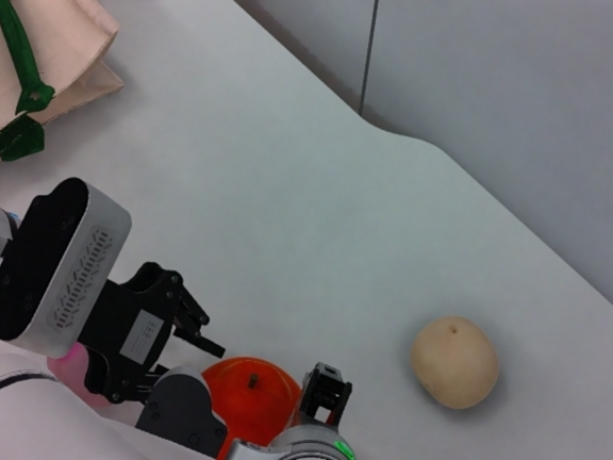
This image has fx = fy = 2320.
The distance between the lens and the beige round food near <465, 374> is 5.0 feet.
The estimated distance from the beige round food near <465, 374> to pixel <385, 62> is 0.8 feet.
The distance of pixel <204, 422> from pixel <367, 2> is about 1.4 feet.
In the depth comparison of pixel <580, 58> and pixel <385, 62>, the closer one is pixel <580, 58>.
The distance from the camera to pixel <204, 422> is 4.1 feet.
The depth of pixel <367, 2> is 5.2 feet.
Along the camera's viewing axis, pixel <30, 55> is 5.1 feet out.
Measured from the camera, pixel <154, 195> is 5.3 feet away.
